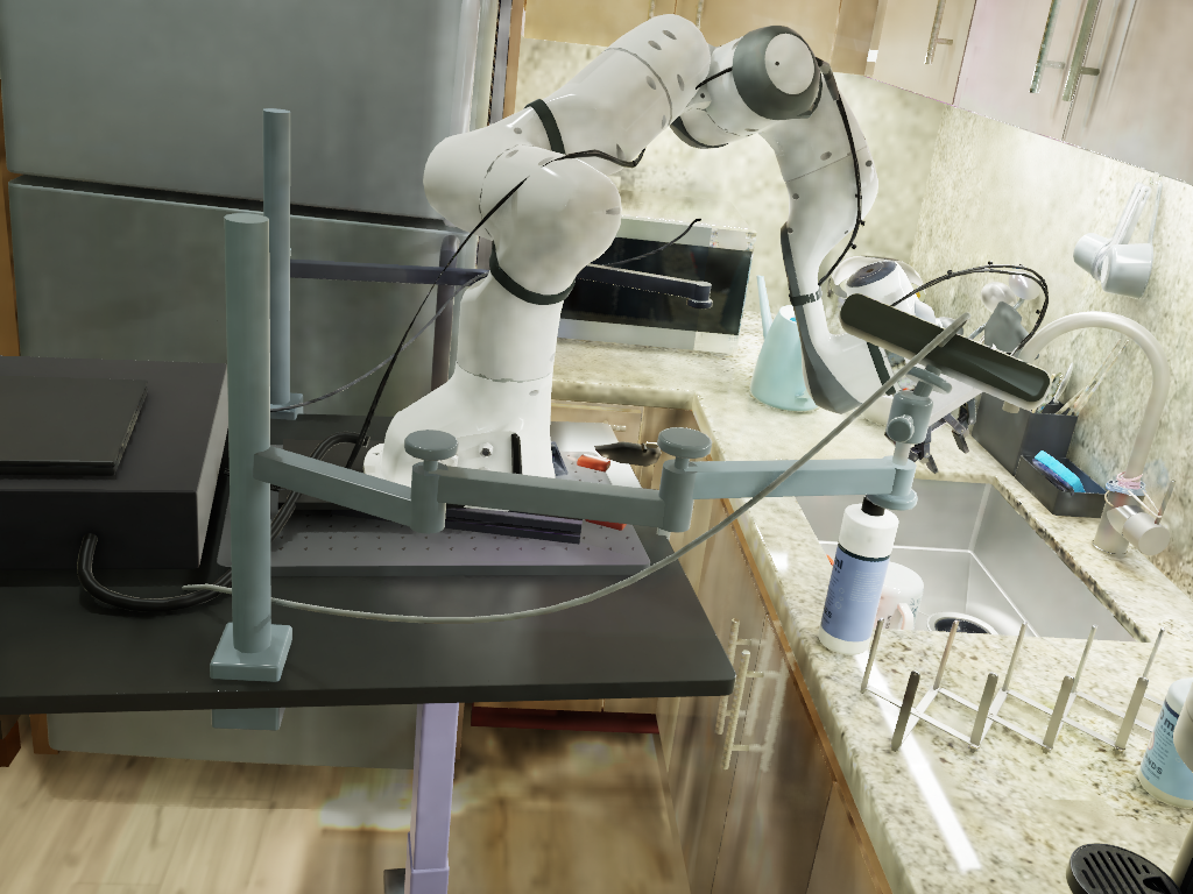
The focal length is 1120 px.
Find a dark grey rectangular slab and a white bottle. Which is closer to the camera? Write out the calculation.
Dark grey rectangular slab: pixel (94, 433), depth ≈ 116.3 cm
White bottle: pixel (848, 588), depth ≈ 130.3 cm
Compare the depths: 116.3 < 130.3
Answer: dark grey rectangular slab
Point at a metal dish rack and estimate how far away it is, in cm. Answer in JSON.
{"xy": [905, 722], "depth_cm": 115.9}
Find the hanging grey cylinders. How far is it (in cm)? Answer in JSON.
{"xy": [1131, 261], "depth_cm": 167.6}
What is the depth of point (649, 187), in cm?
257.2
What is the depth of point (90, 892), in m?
1.983
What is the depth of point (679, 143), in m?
2.538
